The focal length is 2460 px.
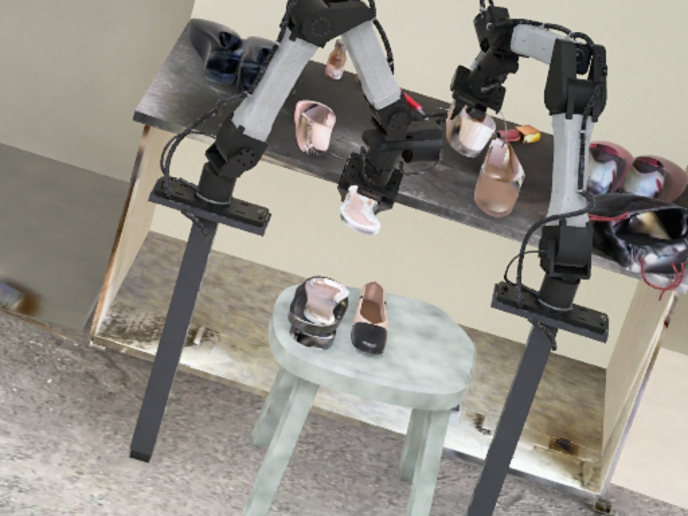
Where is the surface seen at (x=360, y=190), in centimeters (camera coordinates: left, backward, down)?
(-3.0, -441.4, -12.2)

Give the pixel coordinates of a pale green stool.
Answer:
(425, 339)

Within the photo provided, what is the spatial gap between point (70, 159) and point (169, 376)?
1.207 metres

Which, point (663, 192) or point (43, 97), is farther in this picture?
point (43, 97)

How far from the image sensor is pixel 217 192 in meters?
4.245

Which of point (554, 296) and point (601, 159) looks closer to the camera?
point (554, 296)

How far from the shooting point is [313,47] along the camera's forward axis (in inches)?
164.26

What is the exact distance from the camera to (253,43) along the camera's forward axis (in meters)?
4.970

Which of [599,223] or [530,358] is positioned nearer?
[530,358]

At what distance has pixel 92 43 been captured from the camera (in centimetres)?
537.7

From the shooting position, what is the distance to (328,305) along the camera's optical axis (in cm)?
434.9

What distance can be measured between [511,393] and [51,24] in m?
1.584

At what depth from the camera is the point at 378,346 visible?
169.05 inches

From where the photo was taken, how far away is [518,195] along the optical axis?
15.389 feet

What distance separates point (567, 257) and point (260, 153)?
559mm

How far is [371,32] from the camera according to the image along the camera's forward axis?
4201mm

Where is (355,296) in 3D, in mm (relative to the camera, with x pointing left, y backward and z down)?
(-21, -4507, 70)

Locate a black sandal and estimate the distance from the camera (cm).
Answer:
(298, 301), 434.5 cm

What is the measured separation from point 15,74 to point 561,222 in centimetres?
166.8

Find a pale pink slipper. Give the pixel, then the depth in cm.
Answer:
(317, 128), 464.5 cm
